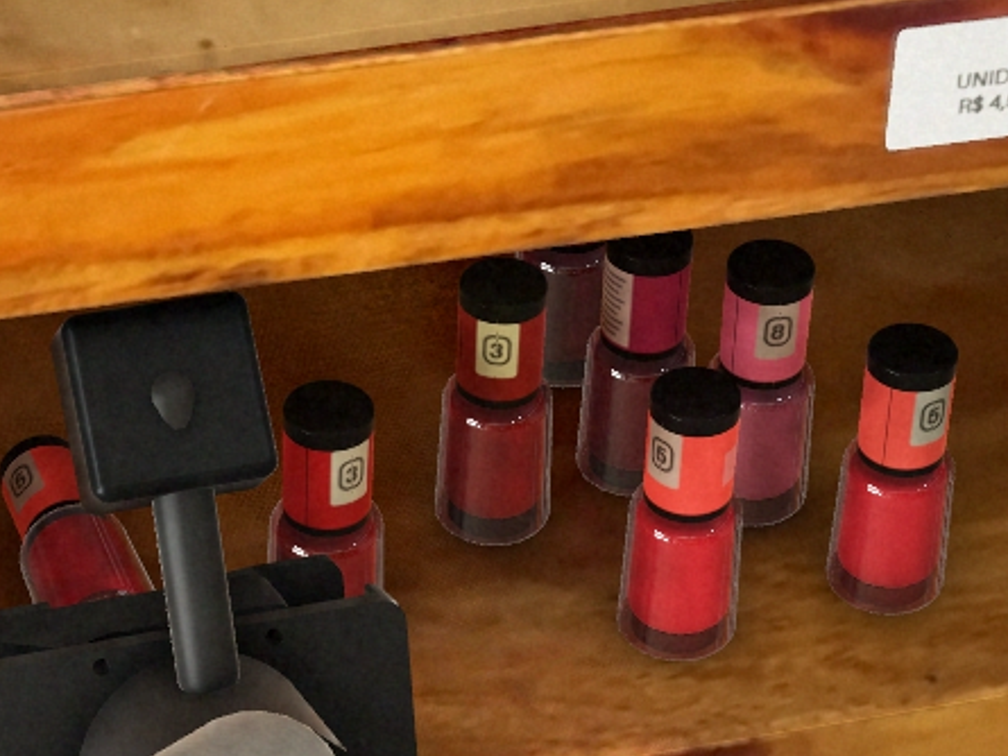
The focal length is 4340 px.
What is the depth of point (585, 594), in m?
1.10
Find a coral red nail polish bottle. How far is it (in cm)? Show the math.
Position in the image: (694, 578)
Edge pixels: (623, 569), (738, 577)
Size in the image = √((738 − 623)² + (577 − 569)²) = 115 px
True size ≈ 2.8 cm
Depth = focal length × true size ÷ size in the image = 4340 × 2.8 ÷ 115 = 105.7 cm
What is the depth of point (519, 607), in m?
1.09
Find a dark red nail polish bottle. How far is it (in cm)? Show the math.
Position in the image: (515, 487)
Edge pixels: (437, 457), (550, 463)
Size in the image = √((550 − 437)² + (463 − 457)²) = 113 px
True size ≈ 2.9 cm
Depth = focal length × true size ÷ size in the image = 4340 × 2.9 ÷ 113 = 111.4 cm
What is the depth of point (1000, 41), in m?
0.94
